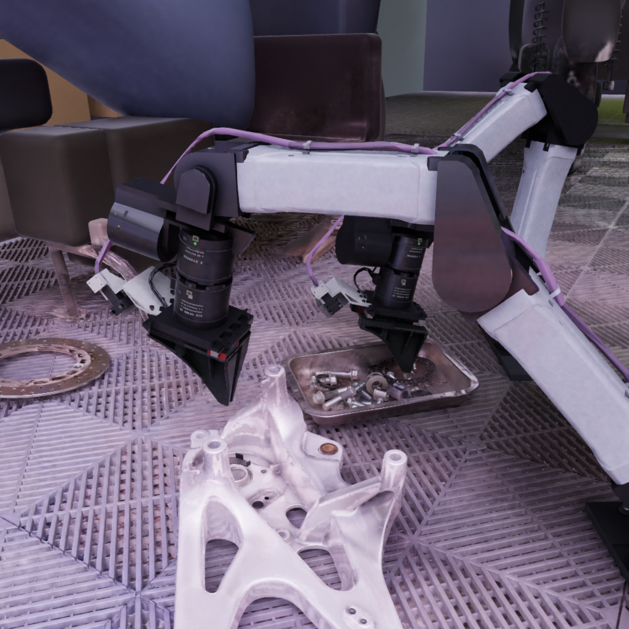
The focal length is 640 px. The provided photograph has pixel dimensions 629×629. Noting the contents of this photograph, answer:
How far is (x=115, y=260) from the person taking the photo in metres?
1.023

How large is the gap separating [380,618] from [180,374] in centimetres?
56.8

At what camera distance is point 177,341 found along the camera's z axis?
0.671 m

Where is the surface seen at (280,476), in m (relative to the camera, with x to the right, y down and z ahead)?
(-0.039, 0.187, 0.735)

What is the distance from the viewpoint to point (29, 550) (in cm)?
66.1

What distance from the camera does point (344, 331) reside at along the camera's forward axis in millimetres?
1154

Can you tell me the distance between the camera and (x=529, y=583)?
23.98 inches

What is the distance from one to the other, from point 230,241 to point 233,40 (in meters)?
0.642

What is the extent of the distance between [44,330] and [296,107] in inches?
29.31

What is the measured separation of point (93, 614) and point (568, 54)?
6.424ft

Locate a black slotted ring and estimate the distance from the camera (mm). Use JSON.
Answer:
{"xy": [399, 381], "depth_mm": 947}

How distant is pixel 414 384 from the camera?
96.3 centimetres

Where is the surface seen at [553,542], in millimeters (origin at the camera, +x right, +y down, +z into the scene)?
(248, 236, 659)

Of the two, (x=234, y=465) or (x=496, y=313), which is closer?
(x=496, y=313)

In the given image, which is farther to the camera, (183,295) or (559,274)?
(559,274)

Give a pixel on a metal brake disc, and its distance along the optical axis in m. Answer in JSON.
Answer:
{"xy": [12, 389], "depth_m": 0.932}

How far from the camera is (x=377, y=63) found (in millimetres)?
1378

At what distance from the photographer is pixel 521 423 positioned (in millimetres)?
869

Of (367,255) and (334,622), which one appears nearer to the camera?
(334,622)
